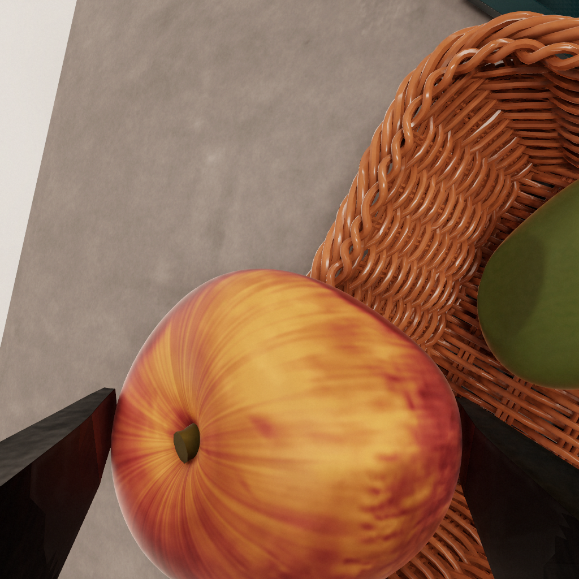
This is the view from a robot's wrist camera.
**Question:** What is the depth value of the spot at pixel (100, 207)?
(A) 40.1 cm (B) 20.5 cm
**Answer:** (A)

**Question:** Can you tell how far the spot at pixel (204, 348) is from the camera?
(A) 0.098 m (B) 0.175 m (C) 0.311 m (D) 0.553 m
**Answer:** (A)

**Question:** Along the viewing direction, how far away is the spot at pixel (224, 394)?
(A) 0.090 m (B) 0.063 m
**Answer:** (A)

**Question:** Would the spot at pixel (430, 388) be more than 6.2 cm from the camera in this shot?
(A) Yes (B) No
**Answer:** (A)

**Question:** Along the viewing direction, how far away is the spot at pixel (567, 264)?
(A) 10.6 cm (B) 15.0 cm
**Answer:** (B)

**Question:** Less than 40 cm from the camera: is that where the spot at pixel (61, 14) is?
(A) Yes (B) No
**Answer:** (B)

